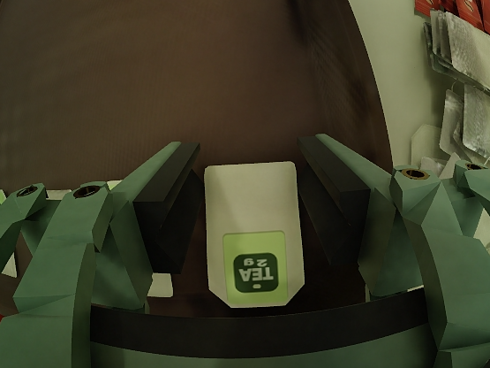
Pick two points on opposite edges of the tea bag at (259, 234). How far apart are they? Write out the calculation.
True span: about 3.8 cm
Edges: (206, 238), (301, 232)
Span in the image = sqrt((301 - 206)^2 + (238 - 232)^2) = 95 px
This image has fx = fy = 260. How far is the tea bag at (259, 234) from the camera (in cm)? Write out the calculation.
Distance = focal length * true span / span in the image = 260 * 3.8 / 95 = 10.4 cm
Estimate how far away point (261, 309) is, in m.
0.106
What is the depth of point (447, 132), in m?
0.109
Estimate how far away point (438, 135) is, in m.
0.122
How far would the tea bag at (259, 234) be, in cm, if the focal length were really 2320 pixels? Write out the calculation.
Distance = focal length * true span / span in the image = 2320 * 3.8 / 95 = 92.8 cm
